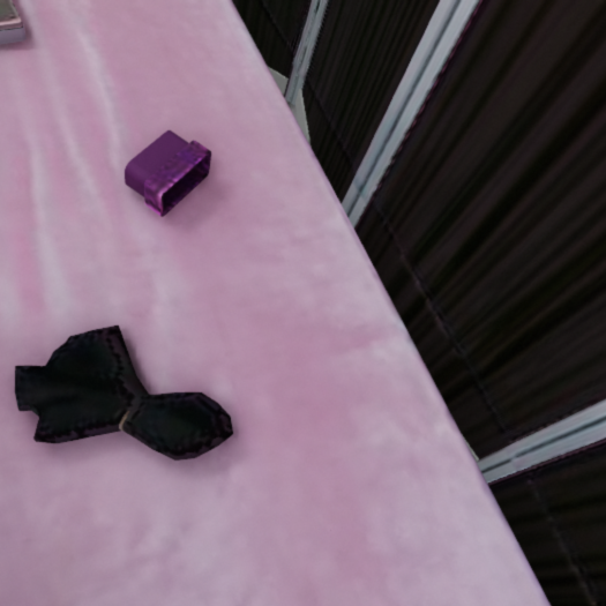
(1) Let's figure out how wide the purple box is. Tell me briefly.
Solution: Just about 6.7 cm.
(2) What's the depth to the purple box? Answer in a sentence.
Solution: The camera is 46.0 cm from the purple box.
